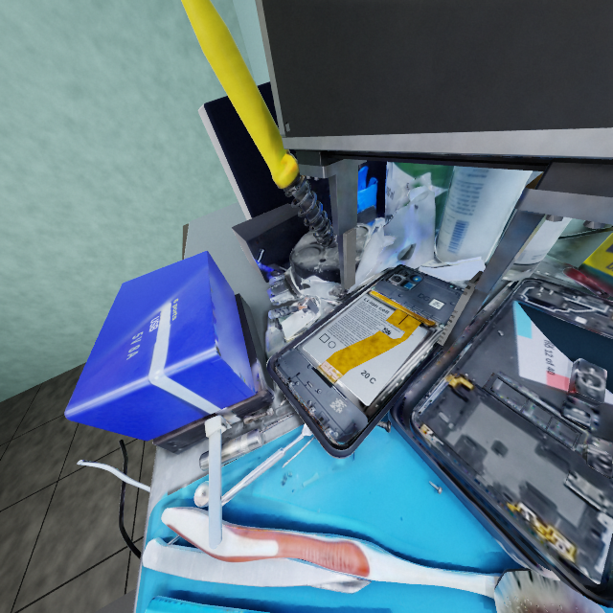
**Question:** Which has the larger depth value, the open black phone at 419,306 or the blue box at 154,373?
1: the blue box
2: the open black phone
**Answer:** 2

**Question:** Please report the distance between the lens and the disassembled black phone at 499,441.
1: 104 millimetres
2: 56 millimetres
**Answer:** 1

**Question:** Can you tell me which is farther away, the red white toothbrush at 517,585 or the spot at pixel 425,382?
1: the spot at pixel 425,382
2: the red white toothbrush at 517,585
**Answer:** 1

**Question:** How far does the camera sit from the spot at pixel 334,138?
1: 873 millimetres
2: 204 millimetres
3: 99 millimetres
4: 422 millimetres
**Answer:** 3

